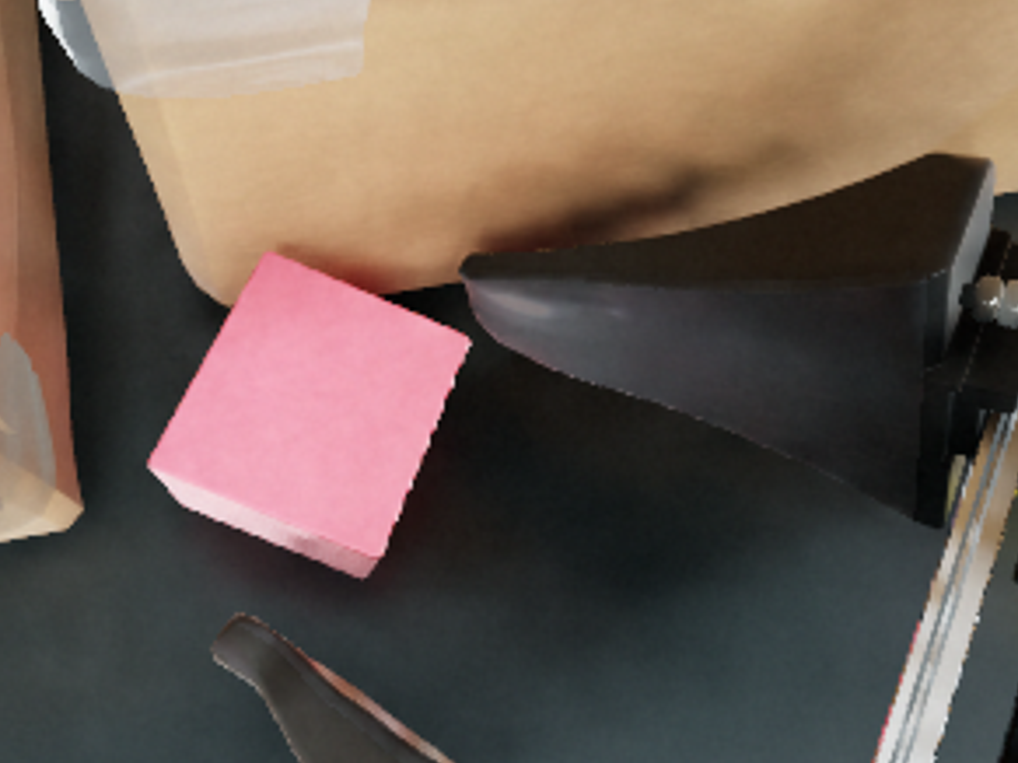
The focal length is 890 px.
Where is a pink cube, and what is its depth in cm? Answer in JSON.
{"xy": [278, 428], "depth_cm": 12.5}
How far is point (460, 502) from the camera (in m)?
0.162
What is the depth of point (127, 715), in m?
0.142
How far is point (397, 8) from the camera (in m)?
0.088
